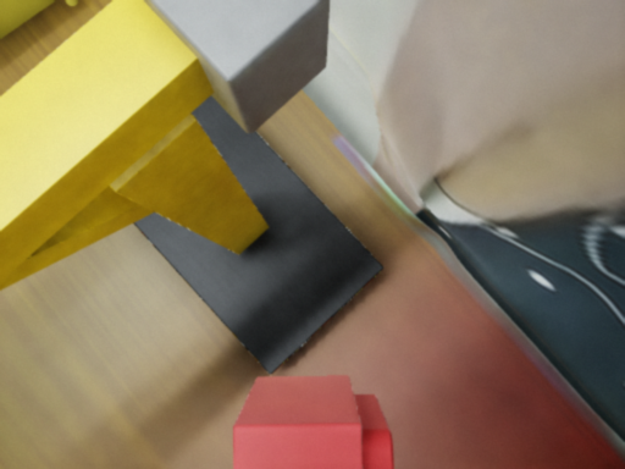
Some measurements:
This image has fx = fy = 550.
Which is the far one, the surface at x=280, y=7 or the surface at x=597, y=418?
The surface at x=597, y=418.

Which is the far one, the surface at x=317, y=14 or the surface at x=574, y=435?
The surface at x=574, y=435.

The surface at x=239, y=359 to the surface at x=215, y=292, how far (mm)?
49 mm.

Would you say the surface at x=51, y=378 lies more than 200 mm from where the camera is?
Yes.

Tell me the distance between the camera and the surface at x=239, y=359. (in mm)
337 mm.

